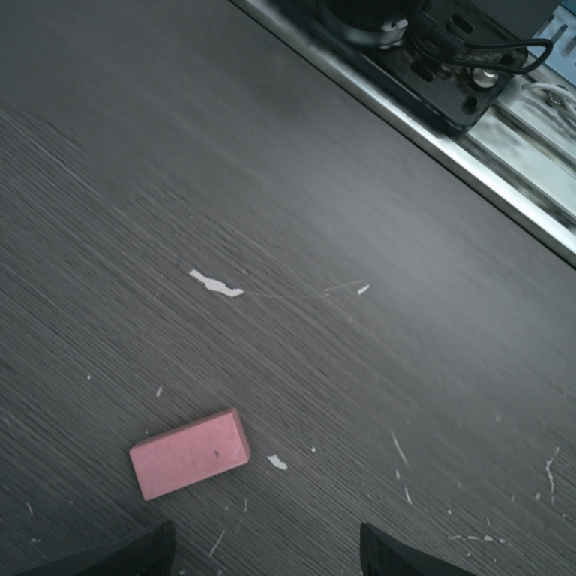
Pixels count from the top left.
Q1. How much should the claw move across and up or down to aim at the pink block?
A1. 5.1 centimeters to the left and 1.2 centimeters up.

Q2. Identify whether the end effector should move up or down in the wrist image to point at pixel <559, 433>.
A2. Up.

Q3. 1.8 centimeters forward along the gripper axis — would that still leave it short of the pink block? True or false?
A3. True.

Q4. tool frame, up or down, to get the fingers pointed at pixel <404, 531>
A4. Down.

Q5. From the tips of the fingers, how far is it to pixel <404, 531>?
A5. Approximately 10.4 centimeters.

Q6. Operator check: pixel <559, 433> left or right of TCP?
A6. Right.

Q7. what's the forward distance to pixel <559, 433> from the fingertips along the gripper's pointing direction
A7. Approximately 6.4 centimeters.

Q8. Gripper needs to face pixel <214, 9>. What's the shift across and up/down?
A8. 4.0 centimeters to the left and 29.0 centimeters up.

